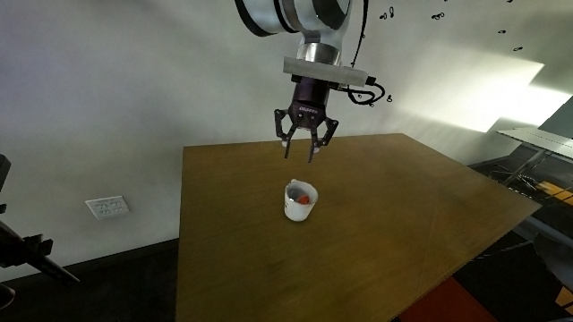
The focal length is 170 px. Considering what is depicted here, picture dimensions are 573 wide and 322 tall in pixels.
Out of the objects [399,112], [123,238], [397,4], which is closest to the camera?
[397,4]

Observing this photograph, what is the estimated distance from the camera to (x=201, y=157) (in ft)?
2.288

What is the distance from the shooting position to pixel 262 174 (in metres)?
0.672

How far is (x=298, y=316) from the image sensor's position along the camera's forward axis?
340 millimetres

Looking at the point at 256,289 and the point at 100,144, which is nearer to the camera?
the point at 256,289

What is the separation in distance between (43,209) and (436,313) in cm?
201.6

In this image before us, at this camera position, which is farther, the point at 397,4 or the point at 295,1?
the point at 397,4

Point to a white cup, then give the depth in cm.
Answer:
[296,191], 54.8 cm

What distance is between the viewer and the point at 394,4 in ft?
2.509

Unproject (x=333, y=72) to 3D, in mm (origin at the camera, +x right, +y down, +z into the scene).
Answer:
(73, -138, 268)

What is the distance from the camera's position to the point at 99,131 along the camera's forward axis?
1.966 ft

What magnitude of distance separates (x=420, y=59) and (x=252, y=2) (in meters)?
1.170

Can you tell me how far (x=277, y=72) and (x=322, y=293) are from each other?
0.759 metres

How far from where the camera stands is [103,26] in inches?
18.57

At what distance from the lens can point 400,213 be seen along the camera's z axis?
622 mm

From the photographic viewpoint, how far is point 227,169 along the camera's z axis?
26.17 inches

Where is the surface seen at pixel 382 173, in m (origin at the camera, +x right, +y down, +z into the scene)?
(0.459, 0.058, 0.827)

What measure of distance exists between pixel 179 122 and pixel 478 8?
1680 millimetres
